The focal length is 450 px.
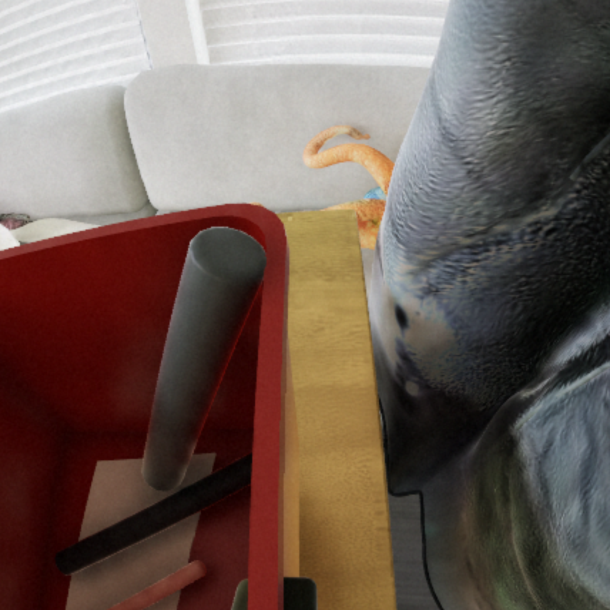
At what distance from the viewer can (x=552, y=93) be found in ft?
0.412

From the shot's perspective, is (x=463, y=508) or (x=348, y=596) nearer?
(x=348, y=596)

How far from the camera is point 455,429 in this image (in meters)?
0.340

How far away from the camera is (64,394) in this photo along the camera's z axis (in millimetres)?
153

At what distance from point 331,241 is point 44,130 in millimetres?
1209

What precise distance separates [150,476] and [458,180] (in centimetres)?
15.5

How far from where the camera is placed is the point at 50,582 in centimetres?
13.3

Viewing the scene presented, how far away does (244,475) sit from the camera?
0.467ft

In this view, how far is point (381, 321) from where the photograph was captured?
1.118 ft

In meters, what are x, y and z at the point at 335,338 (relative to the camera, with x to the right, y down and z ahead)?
(0.017, 0.018, 0.246)

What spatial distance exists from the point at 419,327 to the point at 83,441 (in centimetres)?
19.9

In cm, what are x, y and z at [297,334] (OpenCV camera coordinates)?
(-0.4, 1.6, 25.0)

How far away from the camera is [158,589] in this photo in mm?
123

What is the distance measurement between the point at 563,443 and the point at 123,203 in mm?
1286

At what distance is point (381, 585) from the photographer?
0.159m

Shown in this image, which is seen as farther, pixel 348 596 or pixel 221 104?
pixel 221 104
